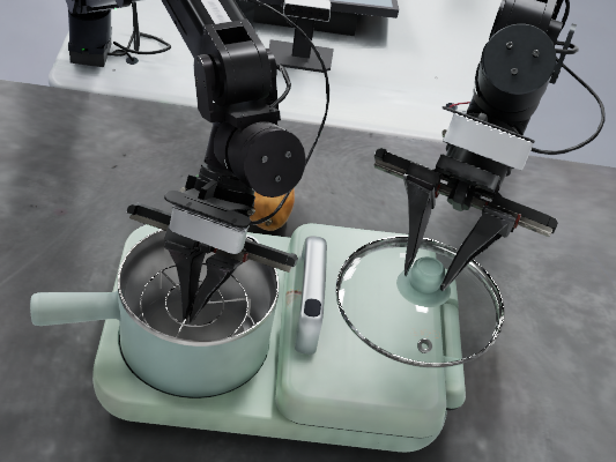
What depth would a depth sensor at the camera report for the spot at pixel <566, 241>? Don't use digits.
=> one thousand two hundred sixty-eight millimetres
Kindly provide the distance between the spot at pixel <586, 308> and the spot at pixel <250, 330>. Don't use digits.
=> four hundred eighty-two millimetres
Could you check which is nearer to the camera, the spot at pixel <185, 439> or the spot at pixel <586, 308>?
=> the spot at pixel <185, 439>
